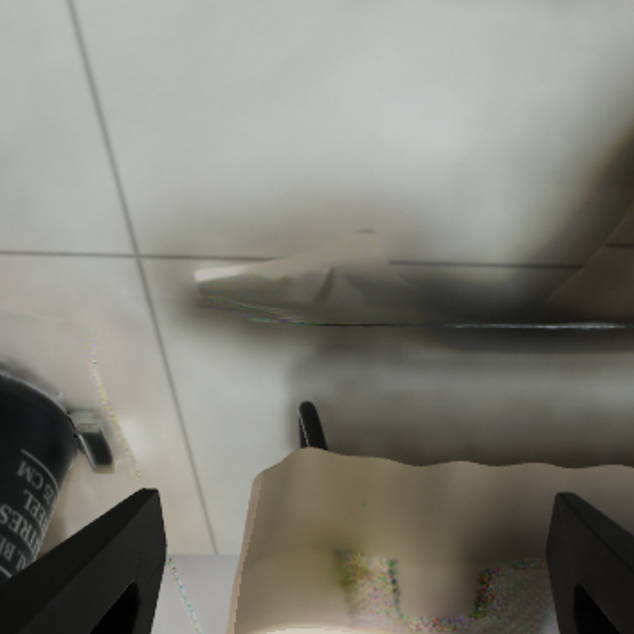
pixel (8, 422) distance to camera: 597 millimeters
lens-to-pixel (143, 17) distance: 396 millimeters
pixel (197, 227) observed depth: 496 millimeters
depth to pixel (616, 519): 430 millimeters
distant one of pixel (463, 181), pixel (287, 314): pixel (287, 314)
